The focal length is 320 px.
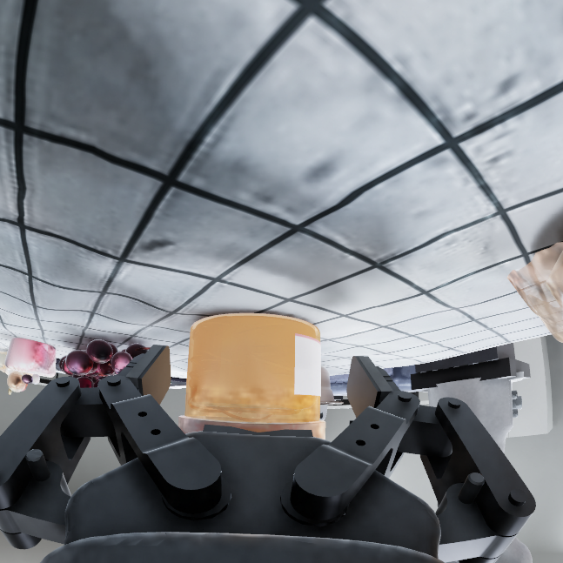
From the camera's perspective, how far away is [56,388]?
8.5 centimetres

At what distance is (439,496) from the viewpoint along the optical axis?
0.079 m

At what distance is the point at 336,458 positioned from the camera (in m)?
0.061

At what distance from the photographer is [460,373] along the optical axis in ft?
1.373

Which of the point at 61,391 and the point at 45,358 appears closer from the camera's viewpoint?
the point at 61,391

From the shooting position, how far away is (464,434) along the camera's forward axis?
79 mm

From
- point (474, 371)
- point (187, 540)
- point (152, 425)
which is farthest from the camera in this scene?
point (474, 371)

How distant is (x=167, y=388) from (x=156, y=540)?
12.3 centimetres

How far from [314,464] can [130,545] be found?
0.044m

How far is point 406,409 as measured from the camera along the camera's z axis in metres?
0.095

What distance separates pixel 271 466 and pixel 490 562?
0.218 ft

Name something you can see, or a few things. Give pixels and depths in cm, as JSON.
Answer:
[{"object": "pink cake", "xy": [36, 355], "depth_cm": 27.4}, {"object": "plastic jar", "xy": [273, 374], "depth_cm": 15.0}]

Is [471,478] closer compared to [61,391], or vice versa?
[471,478]

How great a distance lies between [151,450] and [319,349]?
0.131m

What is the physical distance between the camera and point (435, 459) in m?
0.094

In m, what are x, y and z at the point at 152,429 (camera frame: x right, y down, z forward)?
(-0.031, 0.036, 0.068)

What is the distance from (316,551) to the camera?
23 millimetres

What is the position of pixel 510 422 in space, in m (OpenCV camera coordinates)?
(0.347, 0.201, 0.366)
